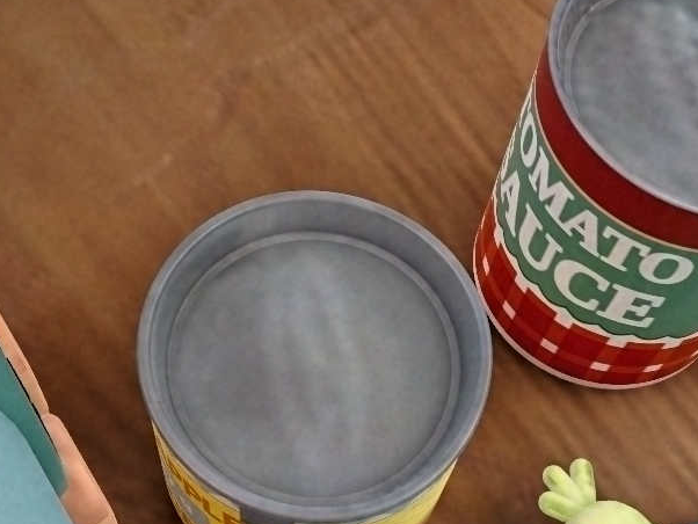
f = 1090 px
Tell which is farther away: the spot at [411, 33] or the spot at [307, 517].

spot at [411, 33]

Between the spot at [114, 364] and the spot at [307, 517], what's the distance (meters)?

0.088

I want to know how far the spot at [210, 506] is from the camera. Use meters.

0.201

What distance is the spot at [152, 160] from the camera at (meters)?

0.286

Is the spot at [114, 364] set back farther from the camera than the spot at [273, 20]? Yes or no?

no

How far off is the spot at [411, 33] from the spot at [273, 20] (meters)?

0.039

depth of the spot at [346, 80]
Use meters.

0.303

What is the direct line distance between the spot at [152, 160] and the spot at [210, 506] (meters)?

0.113

